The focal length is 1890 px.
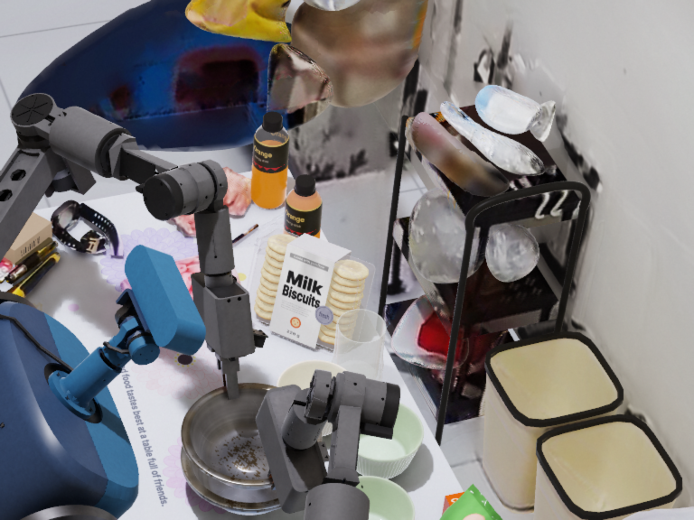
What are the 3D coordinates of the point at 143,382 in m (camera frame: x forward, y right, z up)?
(2.728, -0.293, -0.176)

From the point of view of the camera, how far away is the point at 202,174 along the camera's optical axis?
8.024 feet

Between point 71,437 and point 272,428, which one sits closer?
point 71,437

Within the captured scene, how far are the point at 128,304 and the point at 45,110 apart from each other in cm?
52.8

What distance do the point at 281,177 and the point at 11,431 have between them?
97.4 cm

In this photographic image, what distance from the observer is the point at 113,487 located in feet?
6.957

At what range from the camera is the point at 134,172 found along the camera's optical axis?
2.506 m

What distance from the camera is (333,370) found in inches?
106.38

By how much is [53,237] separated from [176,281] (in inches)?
32.26

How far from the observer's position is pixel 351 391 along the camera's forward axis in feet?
7.132

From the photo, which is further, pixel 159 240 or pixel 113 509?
pixel 159 240

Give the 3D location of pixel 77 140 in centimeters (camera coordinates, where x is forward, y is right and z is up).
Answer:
(253.5, -36.1, 16.0)

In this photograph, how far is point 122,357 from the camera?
2.177 m

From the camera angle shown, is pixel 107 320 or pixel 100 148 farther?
pixel 107 320

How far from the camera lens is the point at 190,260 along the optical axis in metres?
2.831

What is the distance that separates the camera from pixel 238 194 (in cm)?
302.5

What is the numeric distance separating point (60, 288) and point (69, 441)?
0.779 meters
